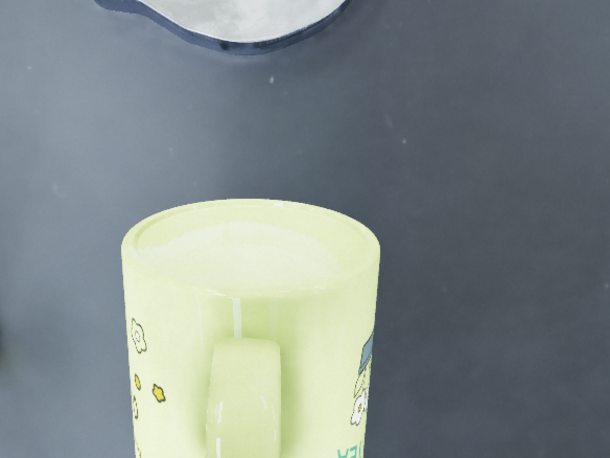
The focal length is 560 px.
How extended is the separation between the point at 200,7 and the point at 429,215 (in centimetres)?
16.6

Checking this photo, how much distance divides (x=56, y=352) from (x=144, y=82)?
0.156 meters

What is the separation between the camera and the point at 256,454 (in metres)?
0.124

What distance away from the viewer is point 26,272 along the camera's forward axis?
0.288 metres

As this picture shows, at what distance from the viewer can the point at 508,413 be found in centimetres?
30.9

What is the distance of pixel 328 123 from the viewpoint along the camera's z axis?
1.028ft

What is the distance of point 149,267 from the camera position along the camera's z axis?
0.155m

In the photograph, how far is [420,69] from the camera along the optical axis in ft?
1.055

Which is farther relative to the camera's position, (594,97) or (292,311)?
(594,97)

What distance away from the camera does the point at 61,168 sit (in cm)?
29.5

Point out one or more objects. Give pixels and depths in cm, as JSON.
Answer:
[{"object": "yellow-green cup", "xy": [263, 417], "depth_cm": 12.8}]

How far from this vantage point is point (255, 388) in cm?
13.2

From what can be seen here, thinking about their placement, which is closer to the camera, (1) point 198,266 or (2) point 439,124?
(1) point 198,266

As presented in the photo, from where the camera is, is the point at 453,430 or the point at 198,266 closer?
the point at 198,266

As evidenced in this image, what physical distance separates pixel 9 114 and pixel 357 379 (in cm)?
24.3

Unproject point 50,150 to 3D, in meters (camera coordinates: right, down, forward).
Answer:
(-0.141, -0.044, 0.296)

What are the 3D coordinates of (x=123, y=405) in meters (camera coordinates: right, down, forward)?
(-0.097, 0.094, 0.288)

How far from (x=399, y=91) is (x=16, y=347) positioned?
0.828 feet
